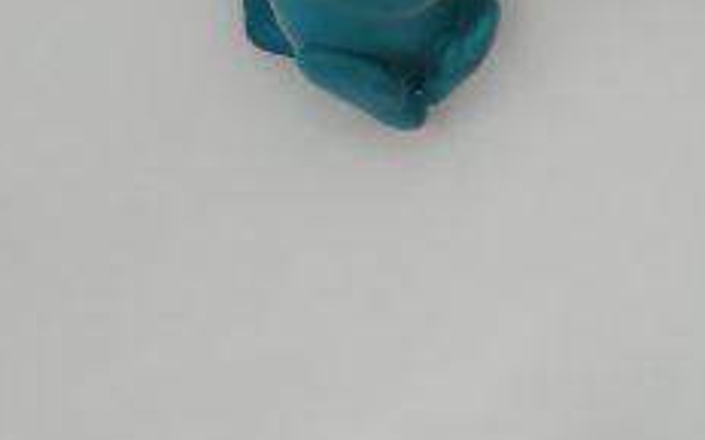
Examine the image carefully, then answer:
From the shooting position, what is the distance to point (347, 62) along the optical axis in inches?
6.91

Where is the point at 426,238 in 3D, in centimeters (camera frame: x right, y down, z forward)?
(1.8, 0.4, 20.8)

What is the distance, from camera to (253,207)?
0.208m

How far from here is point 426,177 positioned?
8.22 inches

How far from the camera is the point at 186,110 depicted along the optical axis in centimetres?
20.9

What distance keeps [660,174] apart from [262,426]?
0.367 ft

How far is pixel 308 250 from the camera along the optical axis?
207 mm

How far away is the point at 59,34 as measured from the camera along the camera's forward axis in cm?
21.0

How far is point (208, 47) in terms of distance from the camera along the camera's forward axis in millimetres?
210

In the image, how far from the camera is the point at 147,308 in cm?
20.5

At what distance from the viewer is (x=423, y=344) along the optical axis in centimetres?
20.6

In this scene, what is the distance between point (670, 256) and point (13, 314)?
15.2 cm

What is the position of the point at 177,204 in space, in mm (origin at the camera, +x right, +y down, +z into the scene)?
(-39, -4, 207)

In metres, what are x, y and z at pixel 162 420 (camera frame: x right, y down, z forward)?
(-0.041, 0.044, 0.204)
